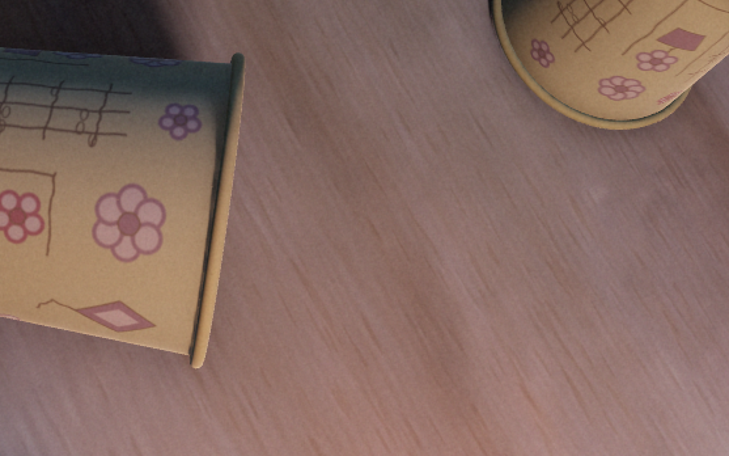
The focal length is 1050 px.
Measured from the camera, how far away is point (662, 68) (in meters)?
0.294

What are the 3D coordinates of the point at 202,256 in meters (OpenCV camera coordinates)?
(-0.033, 0.005, 0.210)

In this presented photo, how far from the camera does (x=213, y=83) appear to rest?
0.221 m

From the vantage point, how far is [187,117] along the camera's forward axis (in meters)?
0.213

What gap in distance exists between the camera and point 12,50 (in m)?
0.225

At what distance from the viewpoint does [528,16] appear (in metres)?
0.310

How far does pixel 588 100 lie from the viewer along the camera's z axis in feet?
1.032

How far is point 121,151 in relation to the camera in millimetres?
208

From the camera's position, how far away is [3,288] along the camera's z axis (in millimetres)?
214

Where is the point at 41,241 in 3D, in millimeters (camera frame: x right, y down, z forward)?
(-65, 3, 208)

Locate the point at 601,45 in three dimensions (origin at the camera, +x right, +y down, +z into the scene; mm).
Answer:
(65, -51, 293)

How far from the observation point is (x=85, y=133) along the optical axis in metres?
0.208
